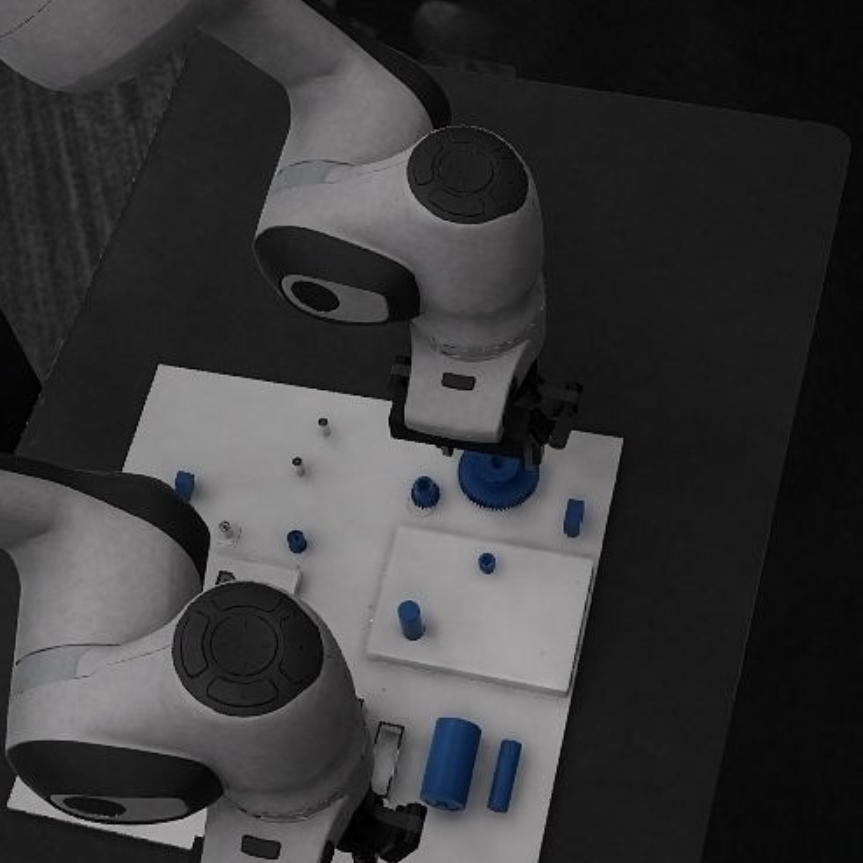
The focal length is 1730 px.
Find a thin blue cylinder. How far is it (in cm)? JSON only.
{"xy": [506, 760], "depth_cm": 121.7}
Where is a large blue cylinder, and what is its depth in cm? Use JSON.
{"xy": [443, 776], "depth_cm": 120.0}
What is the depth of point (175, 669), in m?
0.820
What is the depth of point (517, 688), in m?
1.257
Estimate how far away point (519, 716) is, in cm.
124.7
